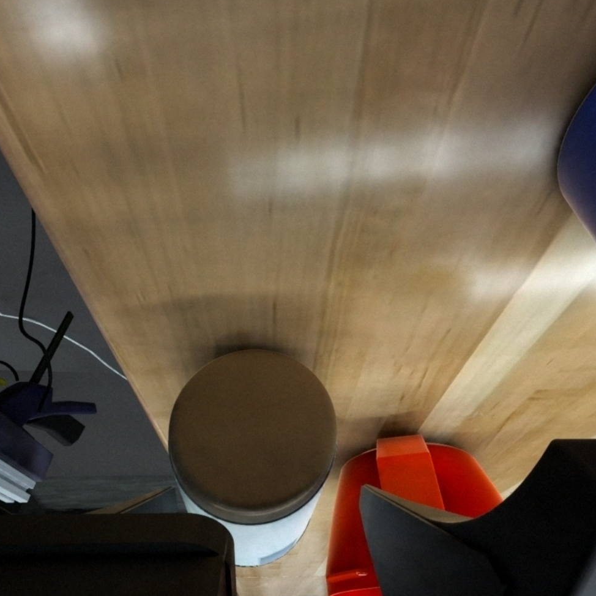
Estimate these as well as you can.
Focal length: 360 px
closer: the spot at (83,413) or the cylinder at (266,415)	cylinder at (266,415)
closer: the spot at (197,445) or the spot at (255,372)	spot at (197,445)
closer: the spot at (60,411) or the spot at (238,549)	spot at (238,549)
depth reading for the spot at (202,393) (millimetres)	149
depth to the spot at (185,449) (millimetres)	133
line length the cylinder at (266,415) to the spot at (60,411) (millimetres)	555
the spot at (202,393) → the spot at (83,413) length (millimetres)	601
